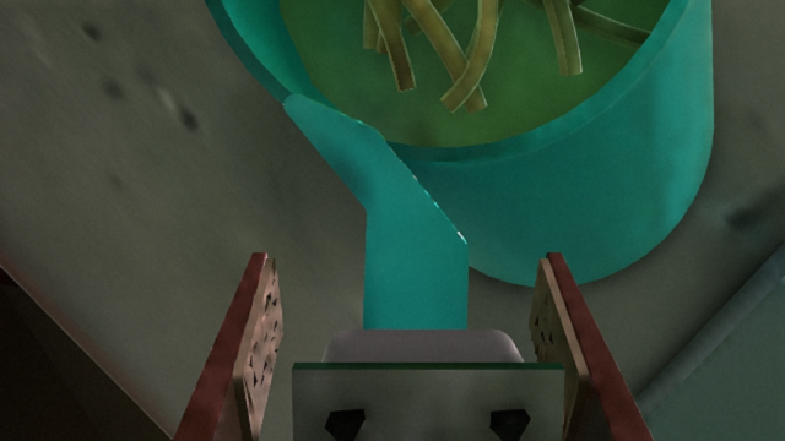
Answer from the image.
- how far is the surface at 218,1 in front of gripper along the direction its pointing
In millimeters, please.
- about 48mm
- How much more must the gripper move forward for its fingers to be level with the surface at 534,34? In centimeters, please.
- about 6.3cm
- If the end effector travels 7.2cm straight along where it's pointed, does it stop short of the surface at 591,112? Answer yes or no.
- no
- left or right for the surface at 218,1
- left
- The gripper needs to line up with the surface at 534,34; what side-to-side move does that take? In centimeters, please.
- right: 3.9cm
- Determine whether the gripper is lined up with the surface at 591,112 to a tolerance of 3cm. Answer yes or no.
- no
